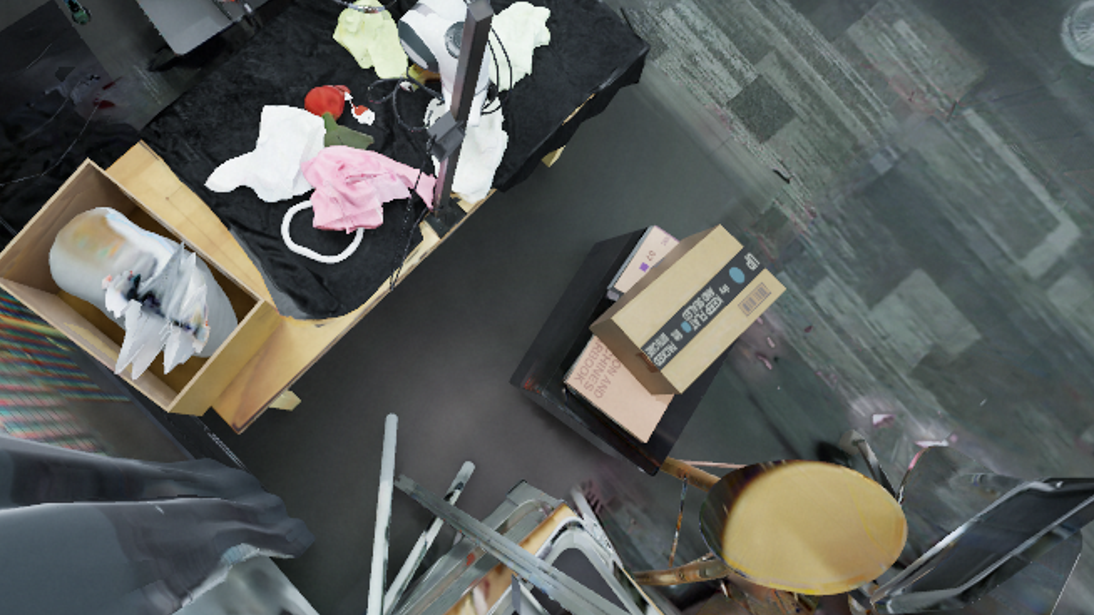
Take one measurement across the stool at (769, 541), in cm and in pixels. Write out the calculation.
Real size ~ 26.5 cm
Edges: (767, 586), (775, 461)
Size in pixels = sqrt((775 - 767)**2 + (586 - 461)**2) = 125 px
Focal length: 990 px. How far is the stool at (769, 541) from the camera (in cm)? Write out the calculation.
Depth = focal length * real size / size in pixels = 990 * 26.5 / 125 = 209.9 cm
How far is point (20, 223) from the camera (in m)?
2.891
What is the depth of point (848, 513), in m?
2.150
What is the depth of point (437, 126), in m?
1.407
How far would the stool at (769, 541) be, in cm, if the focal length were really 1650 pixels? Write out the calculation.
Depth = focal length * real size / size in pixels = 1650 * 26.5 / 125 = 349.8 cm
